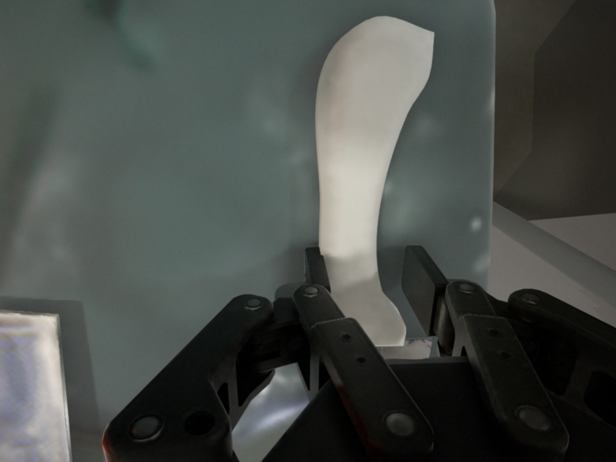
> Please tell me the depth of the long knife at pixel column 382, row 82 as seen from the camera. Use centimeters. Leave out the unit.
12.9
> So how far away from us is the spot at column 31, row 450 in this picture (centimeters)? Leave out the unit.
18.7
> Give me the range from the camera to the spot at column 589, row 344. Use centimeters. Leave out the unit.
10.3
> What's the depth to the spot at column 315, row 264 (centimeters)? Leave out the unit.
14.7
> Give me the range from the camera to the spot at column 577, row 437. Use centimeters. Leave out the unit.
7.6
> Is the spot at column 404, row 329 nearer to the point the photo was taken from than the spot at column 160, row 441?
No
